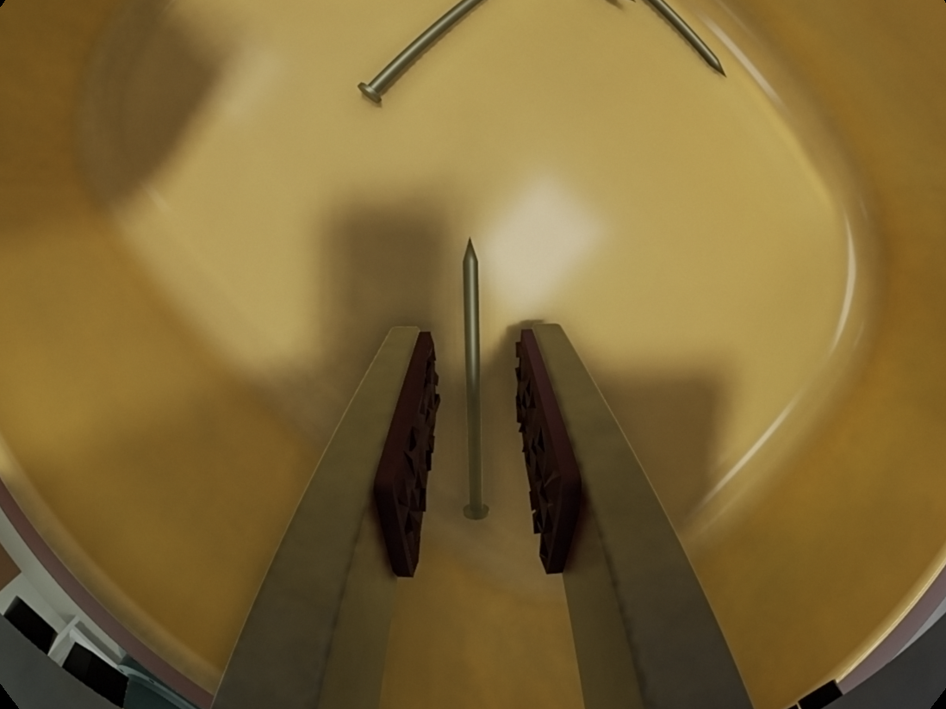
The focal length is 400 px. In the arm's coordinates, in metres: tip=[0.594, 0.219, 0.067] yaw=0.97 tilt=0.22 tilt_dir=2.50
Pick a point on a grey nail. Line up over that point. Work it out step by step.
Grey nail: pixel (394, 68)
Spot straight below the gripper: (476, 365)
Offset right in the picture ≈ -0.015 m
Offset up in the picture ≈ 0.061 m
Picture right, in the arm's axes = (cos(yaw), sin(yaw)) = (cos(0.97), sin(0.97)) = (0.565, 0.825)
Picture up, in the arm's axes = (-sin(yaw), cos(yaw)) = (-0.825, 0.565)
Move = offset right × picture right + offset up × picture up = -0.015 × (0.565, 0.825) + 0.061 × (-0.825, 0.565) = (-0.059, 0.022) m
Target = tip + move = (0.594, 0.219) + (-0.059, 0.022) = (0.535, 0.241) m
Distance to move = √((-0.059)² + 0.022²) = 0.063 m
Lined up already (within 0.02 m)? 0.063 ≥ 0.02, so no
